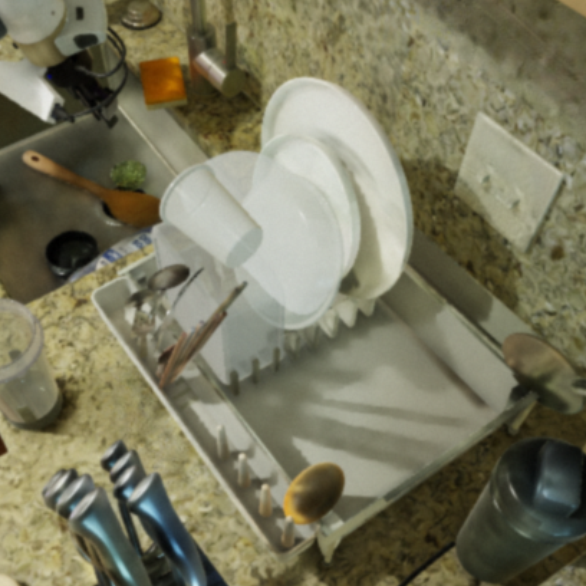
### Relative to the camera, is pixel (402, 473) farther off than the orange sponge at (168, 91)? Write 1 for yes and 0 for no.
0

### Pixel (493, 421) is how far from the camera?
~72.4 cm.

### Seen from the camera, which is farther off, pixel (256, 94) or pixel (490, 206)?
Pixel (256, 94).

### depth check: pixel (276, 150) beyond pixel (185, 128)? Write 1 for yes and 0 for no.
0

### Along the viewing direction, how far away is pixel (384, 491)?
~74.5 cm.

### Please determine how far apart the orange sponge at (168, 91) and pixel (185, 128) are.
~7.1 cm.

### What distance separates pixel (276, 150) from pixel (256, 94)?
~37.2 cm.

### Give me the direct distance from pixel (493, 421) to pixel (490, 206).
~24.9 cm.

